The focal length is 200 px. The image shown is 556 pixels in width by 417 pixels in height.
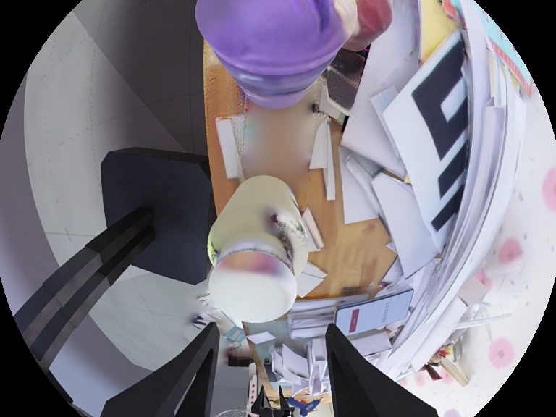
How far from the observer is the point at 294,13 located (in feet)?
0.14

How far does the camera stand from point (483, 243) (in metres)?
0.18

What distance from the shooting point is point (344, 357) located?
0.06 meters

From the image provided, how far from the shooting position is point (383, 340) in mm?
328

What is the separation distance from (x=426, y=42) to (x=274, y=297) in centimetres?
29.8

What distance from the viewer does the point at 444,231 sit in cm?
23.2

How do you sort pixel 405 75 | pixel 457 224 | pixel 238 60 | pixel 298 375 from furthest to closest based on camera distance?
1. pixel 298 375
2. pixel 457 224
3. pixel 405 75
4. pixel 238 60

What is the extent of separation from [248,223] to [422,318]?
1.430 feet

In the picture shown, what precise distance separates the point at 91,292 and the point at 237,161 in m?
0.61

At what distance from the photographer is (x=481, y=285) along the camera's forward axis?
0.27m

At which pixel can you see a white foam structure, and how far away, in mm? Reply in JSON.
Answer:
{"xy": [297, 371], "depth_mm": 324}

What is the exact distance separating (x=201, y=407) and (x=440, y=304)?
0.34m

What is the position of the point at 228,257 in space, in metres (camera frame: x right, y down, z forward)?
(-0.026, 0.025, 0.098)

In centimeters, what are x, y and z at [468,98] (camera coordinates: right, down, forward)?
(25.3, -14.5, 14.3)

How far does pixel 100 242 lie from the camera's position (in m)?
0.44

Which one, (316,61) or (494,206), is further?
(494,206)

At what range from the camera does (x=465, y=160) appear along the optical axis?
182 mm

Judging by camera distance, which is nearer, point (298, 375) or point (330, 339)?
point (330, 339)
